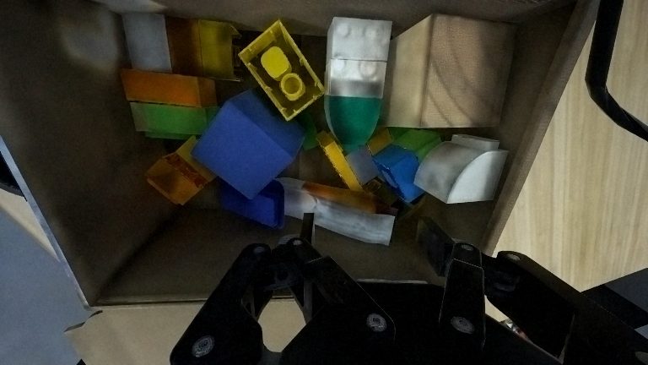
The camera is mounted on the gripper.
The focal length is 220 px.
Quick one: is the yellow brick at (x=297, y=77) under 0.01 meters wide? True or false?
False.
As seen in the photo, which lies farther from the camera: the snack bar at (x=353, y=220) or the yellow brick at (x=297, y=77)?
The more distant is the snack bar.
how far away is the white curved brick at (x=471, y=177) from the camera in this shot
Its depth is about 0.119 meters.
